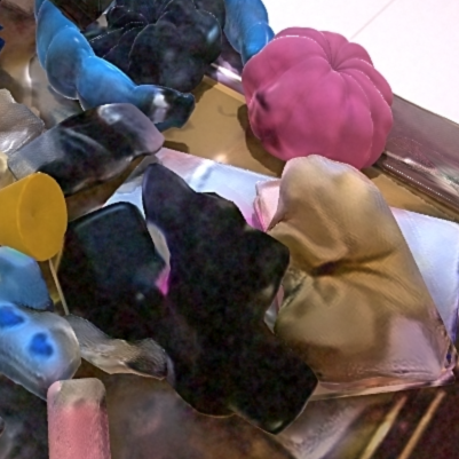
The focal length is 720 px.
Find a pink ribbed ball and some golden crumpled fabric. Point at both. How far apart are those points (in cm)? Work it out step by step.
Pink ribbed ball: at (334, 81), depth ≈ 45.3 cm
Golden crumpled fabric: at (374, 311), depth ≈ 35.5 cm
Gap in the image plane ≈ 13.6 cm
Depth gap = 45.3 - 35.5 = 9.8 cm
Straight-line distance = sqrt(gap in the image plane^2 + depth gap^2) = sqrt(13.6^2 + 9.8^2) = 16.8 cm
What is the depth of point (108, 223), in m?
0.401
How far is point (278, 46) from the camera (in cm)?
47.5
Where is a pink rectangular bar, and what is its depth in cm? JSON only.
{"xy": [77, 440], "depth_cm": 31.4}
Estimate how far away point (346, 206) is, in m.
0.392
